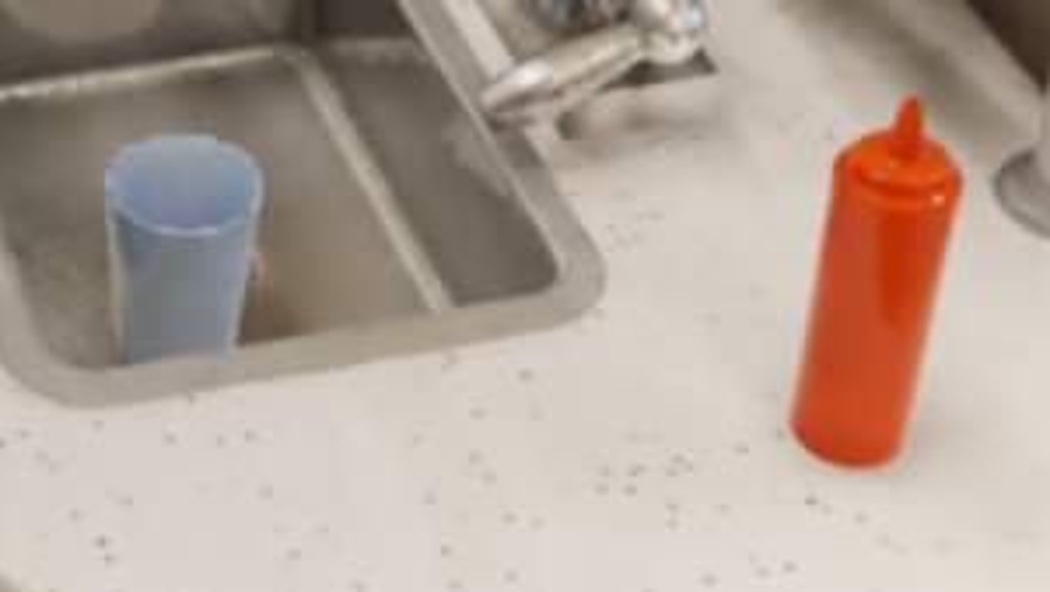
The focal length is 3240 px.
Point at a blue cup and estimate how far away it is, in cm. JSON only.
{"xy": [211, 190], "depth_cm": 102.1}
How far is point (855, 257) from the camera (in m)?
0.867
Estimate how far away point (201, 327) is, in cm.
100.6
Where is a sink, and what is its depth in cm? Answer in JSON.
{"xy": [124, 8], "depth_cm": 112.7}
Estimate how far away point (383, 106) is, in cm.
108.9
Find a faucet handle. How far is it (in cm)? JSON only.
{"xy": [663, 19], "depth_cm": 98.3}
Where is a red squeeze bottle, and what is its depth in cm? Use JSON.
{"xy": [855, 338], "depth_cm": 87.9}
